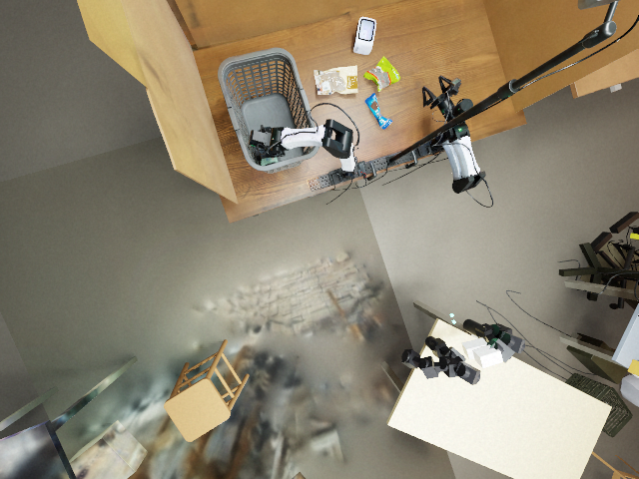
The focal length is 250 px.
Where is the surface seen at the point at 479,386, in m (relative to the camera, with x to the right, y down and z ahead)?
(0.932, 0.857, 1.440)

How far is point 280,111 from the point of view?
3.960 feet

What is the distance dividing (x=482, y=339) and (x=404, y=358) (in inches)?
15.21

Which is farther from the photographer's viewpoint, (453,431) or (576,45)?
(453,431)

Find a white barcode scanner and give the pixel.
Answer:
[362,30]

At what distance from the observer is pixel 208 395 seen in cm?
150.4

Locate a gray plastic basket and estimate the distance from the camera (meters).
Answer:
(255, 113), 1.192 meters

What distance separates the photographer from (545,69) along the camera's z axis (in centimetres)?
53.0

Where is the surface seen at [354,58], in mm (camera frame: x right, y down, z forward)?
(183, -936, 1278)

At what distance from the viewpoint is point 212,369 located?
160.6cm

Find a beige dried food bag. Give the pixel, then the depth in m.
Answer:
[331,82], 1.239 m

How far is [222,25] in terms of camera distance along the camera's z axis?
3.567 feet

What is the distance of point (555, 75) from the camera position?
3.869ft

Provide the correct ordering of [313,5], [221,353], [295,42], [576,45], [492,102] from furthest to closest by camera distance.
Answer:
[221,353] > [295,42] > [313,5] > [492,102] > [576,45]

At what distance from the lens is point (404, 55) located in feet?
4.31

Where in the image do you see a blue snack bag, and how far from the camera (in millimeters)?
(369, 100), 1273 millimeters

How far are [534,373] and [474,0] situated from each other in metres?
2.17

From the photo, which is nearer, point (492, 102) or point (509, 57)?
point (492, 102)

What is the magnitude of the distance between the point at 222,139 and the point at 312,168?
45.5 cm

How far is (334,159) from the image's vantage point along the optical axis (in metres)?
1.28

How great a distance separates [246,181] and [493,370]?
175.6 cm
